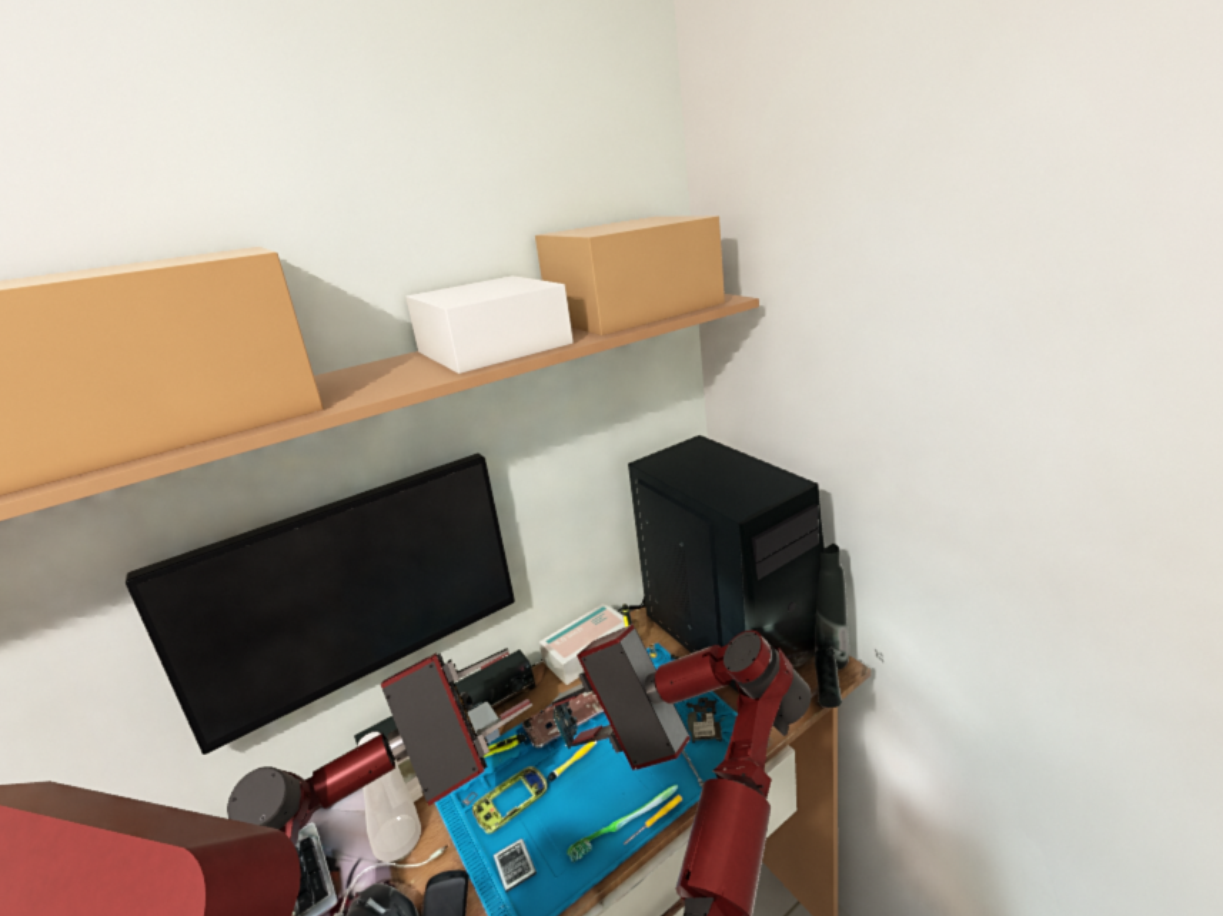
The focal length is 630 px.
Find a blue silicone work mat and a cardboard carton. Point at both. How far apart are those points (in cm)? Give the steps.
Blue silicone work mat: at (545, 823), depth ~ 93.4 cm
Cardboard carton: at (237, 358), depth ~ 70.6 cm
Difference in the image plane ~ 73.8 cm
Depth difference = 93.4 - 70.6 = 22.8 cm
Distance = sqrt(difference in the image plane**2 + depth difference**2) = sqrt(73.8**2 + 22.8**2) = 77.2 cm
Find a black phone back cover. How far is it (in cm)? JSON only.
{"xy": [448, 912], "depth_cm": 82.9}
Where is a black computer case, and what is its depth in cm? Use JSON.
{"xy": [711, 581], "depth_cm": 108.3}
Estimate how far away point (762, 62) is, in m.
1.032
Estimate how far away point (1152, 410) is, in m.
0.729
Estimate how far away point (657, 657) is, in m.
1.226
